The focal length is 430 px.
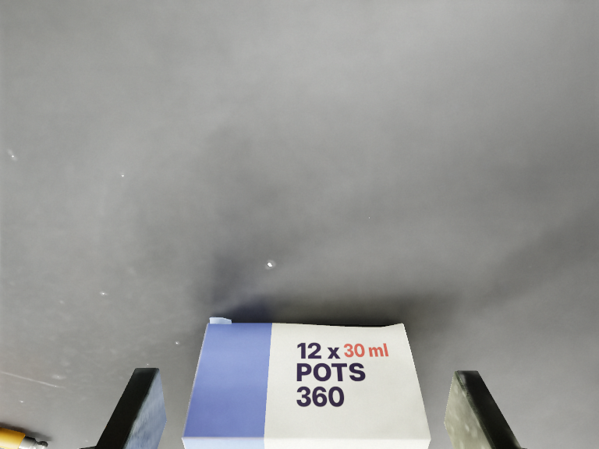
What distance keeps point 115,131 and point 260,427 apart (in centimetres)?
9.2

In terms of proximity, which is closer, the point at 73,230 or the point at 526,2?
the point at 526,2

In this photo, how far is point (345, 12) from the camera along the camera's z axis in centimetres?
9.5

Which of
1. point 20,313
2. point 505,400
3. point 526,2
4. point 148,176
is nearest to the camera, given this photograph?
point 526,2

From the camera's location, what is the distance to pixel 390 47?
10.0 centimetres

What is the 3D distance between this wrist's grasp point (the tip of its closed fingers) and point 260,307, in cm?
2.5

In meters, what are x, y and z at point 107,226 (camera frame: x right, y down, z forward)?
(-0.059, 0.001, 0.131)

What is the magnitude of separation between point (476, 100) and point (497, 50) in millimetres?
12

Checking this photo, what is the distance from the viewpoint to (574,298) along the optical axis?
0.148m

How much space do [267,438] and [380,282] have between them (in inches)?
2.34

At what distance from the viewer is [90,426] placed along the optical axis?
20.0 cm

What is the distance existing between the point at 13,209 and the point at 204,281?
2.38 inches

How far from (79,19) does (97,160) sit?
0.119 feet

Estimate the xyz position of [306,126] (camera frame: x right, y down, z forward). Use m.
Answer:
(0.002, -0.025, 0.111)

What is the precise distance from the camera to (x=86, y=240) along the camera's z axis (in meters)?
0.134

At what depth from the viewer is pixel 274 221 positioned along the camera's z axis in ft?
0.424

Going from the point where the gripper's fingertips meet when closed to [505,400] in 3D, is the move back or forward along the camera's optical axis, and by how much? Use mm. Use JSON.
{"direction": "forward", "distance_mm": 44}

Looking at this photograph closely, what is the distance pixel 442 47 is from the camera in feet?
0.326

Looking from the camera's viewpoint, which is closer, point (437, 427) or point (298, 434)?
point (298, 434)

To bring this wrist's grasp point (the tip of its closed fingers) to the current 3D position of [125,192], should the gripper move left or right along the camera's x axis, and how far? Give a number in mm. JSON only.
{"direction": "left", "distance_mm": 53}

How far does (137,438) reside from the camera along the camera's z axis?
106 mm

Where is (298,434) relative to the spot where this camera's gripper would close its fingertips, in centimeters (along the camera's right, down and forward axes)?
(-0.2, 1.5, -1.8)

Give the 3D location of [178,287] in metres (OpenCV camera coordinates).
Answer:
(-0.041, 0.021, 0.146)

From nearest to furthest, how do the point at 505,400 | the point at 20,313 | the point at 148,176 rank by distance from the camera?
the point at 148,176 < the point at 20,313 < the point at 505,400

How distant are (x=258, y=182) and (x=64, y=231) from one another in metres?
0.064

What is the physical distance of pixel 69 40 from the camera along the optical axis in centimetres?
9.9

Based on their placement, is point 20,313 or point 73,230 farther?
point 20,313
